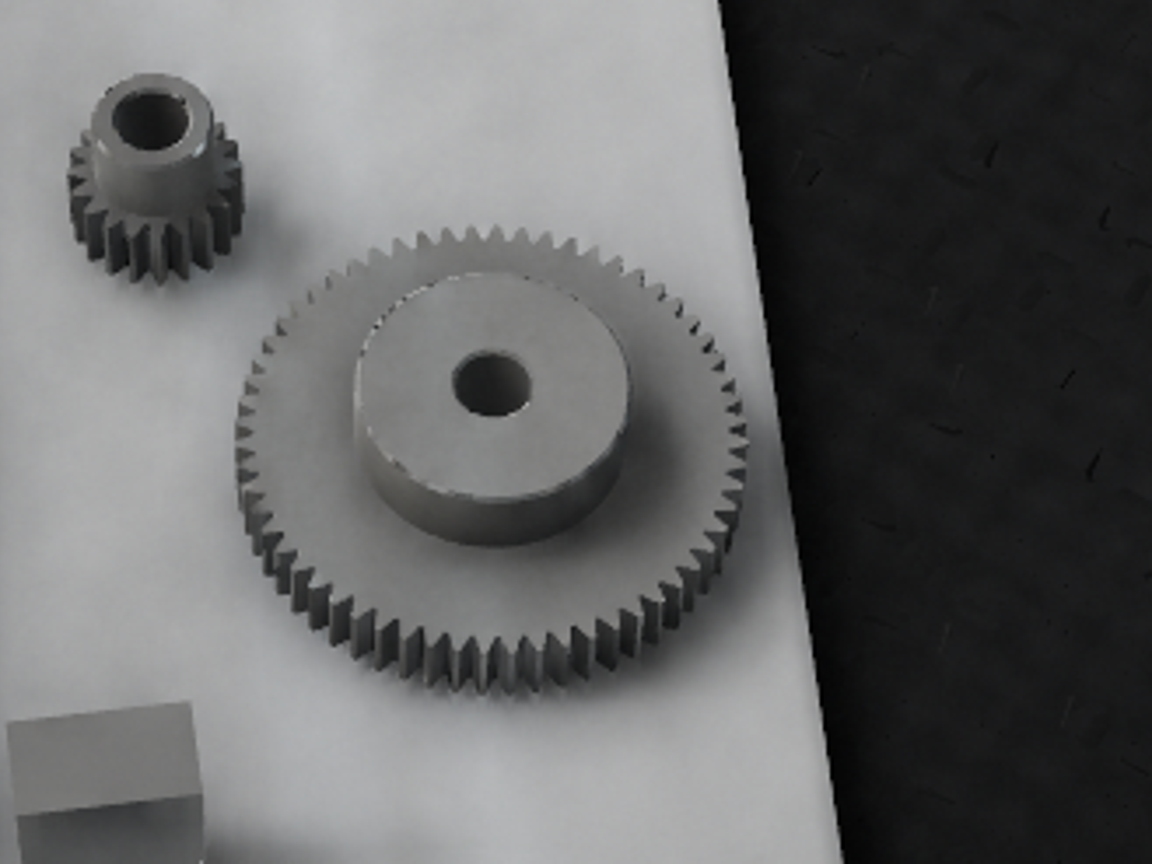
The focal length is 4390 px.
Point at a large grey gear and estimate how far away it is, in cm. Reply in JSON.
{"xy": [400, 428], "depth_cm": 52.5}
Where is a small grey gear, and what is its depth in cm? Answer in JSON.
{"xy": [124, 173], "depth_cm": 55.1}
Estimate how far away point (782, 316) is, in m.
0.567
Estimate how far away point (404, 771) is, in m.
0.520
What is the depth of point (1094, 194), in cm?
57.8
